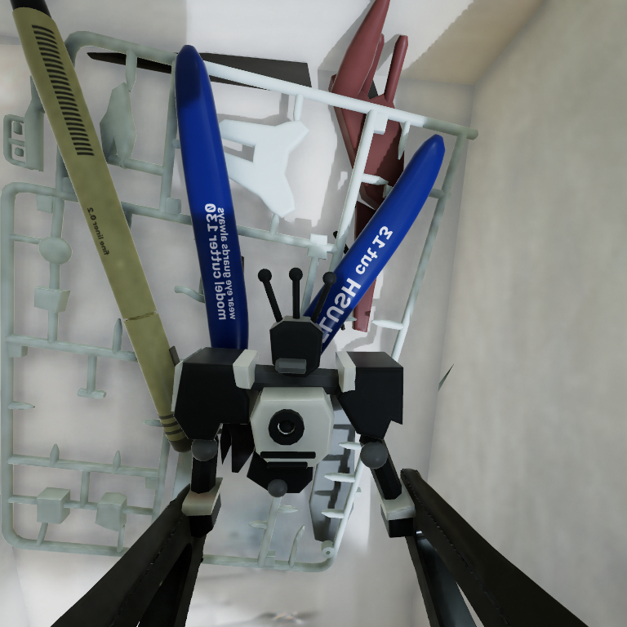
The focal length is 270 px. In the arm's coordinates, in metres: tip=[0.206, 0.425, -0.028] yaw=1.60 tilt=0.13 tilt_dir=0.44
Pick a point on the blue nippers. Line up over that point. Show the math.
Blue nippers: pixel (195, 131)
Spot straight below the gripper: (297, 407)
Offset right in the image: about -0.024 m
Offset up in the image: about 0.102 m
Image right, in the arm's axes = (cos(yaw), sin(yaw)) = (cos(1.60), sin(1.60)) = (-0.029, 1.000)
Image up, in the arm's axes = (-sin(yaw), cos(yaw)) = (-1.000, -0.029)
Move = offset right * image right + offset up * image up = -0.024 * (-0.029, 1.000) + 0.102 * (-1.000, -0.029) = (-0.101, -0.027) m
Goal = tip + move = (0.206, 0.425) + (-0.101, -0.027) = (0.105, 0.398) m
Length of the move = sqrt((-0.101)^2 + (-0.027)^2) = 0.105 m
Already lined up (within 0.02 m)? 0.105 >= 0.02, so no
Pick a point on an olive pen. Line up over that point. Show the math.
Olive pen: pixel (100, 186)
Spot straight below the gripper: (297, 407)
Offset right in the image: about -0.051 m
Offset up in the image: about 0.089 m
Image right, in the arm's axes = (cos(yaw), sin(yaw)) = (cos(1.60), sin(1.60)) = (-0.029, 1.000)
Image up, in the arm's axes = (-sin(yaw), cos(yaw)) = (-1.000, -0.029)
Move = offset right * image right + offset up * image up = -0.051 * (-0.029, 1.000) + 0.089 * (-1.000, -0.029) = (-0.088, -0.054) m
Goal = tip + move = (0.206, 0.425) + (-0.088, -0.054) = (0.118, 0.371) m
Length of the move = sqrt((-0.088)^2 + (-0.054)^2) = 0.103 m
Already lined up (within 0.02 m)? 0.103 >= 0.02, so no
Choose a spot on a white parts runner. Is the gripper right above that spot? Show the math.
White parts runner: pixel (51, 498)
Spot straight below the gripper: (297, 407)
Offset right in the image: about -0.095 m
Offset up in the image: about -0.017 m
Image right, in the arm's axes = (cos(yaw), sin(yaw)) = (cos(1.60), sin(1.60)) = (-0.029, 1.000)
Image up, in the arm's axes = (-sin(yaw), cos(yaw)) = (-1.000, -0.029)
Move = offset right * image right + offset up * image up = -0.095 * (-0.029, 1.000) + (-0.017) * (-1.000, -0.029) = (0.020, -0.095) m
Goal = tip + move = (0.206, 0.425) + (0.020, -0.095) = (0.226, 0.330) m
Length of the move = sqrt(0.020^2 + (-0.095)^2) = 0.097 m
Lined up (within 0.02 m)? 0.097 >= 0.02, so no
